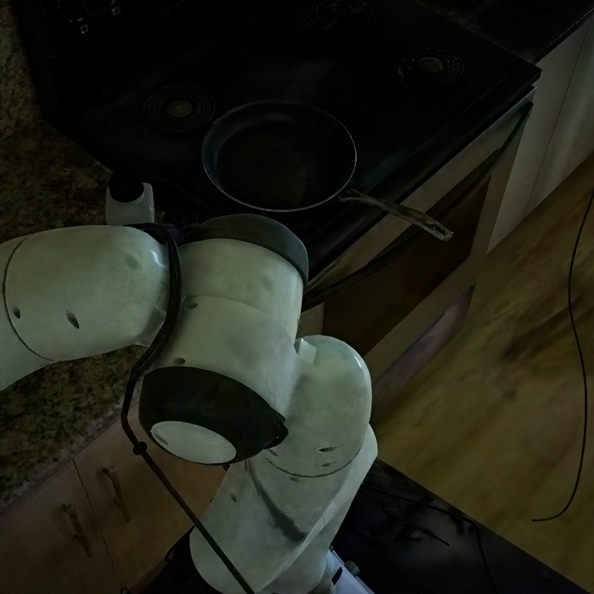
> Tell me how far into the scene the spot at [177, 242] sits, measured from the camera. Measure in m. Return JSON.
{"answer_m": 0.73}
> Work out how far the spot at [240, 22] is from the camera's viewpoint. Measure in m. Return JSON.
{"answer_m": 1.89}
> what depth is the frying pan located at [244, 163] at
Measure in m. Return JSON.
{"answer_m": 1.62}
> what is distance of the spot at [509, 162] to the camera
Measure in m. Return JSON.
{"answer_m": 2.01}
> What's the depth to the spot at [456, 327], in m? Return JSON.
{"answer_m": 2.50}
> From where the camera stands, is the spot at [225, 261] or the spot at [25, 125] closer? Return JSON.
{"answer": "spot at [225, 261]"}
> Now find how far the spot at [240, 22] is from the spot at [225, 261]. Measure in m. Return JSON.
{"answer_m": 1.30}
> what is distance of the spot at [423, 449] to the camera
Measure in m. Return JSON.
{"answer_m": 2.39}
